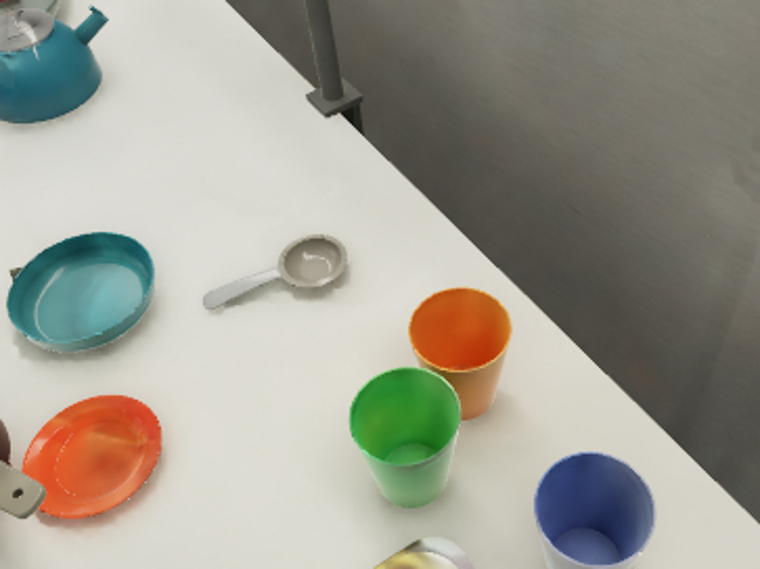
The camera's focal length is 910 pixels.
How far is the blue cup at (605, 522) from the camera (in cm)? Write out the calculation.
True span ≈ 7.4 cm
Opposite edges: (540, 538), (654, 510)
Span in pixels = √((654 − 540)² + (538 − 510)²) = 117 px
Distance from the camera = focal length × true span ÷ span in pixels = 910 × 7.4 ÷ 117 = 57.6 cm
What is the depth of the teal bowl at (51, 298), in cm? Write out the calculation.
True span ≈ 12.1 cm
Opposite edges: (8, 291), (154, 291)
Span in pixels = 154 − 8 = 146 px
Distance from the camera = focal length × true span ÷ span in pixels = 910 × 12.1 ÷ 146 = 75.4 cm
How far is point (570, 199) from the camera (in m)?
1.217
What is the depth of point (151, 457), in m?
0.649
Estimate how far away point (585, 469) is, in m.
0.579
